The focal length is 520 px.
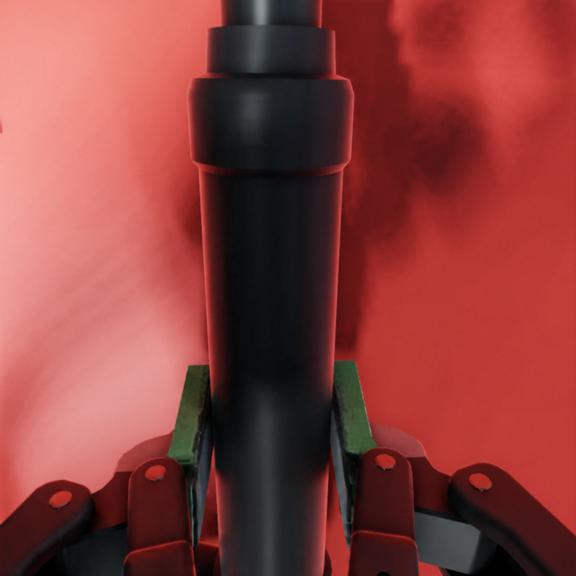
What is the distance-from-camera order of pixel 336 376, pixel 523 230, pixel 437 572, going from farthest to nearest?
pixel 437 572 > pixel 523 230 > pixel 336 376

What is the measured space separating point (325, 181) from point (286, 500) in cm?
8.1

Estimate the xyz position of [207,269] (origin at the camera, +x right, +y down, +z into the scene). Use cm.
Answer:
(-1.8, -0.4, 11.7)

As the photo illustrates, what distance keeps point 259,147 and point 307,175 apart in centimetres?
1.1

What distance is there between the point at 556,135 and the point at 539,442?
10.3 centimetres

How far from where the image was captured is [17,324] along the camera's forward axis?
0.560ft

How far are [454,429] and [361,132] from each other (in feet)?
0.341

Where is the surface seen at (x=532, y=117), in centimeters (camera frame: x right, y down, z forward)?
(7.6, -5.3, 16.0)

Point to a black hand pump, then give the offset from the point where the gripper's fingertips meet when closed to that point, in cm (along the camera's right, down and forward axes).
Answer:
(274, 388), offset (0.2, -0.9, -4.0)

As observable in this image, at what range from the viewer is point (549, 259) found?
0.549 ft

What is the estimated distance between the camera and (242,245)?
0.107 m

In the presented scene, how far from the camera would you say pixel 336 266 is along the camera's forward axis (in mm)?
119

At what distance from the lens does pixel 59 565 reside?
0.105 m

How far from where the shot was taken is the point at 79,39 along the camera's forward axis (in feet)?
0.510

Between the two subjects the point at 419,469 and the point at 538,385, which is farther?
the point at 538,385

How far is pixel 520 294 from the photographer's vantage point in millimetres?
169

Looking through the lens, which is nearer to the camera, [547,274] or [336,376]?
[336,376]

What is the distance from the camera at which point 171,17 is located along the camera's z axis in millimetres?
155
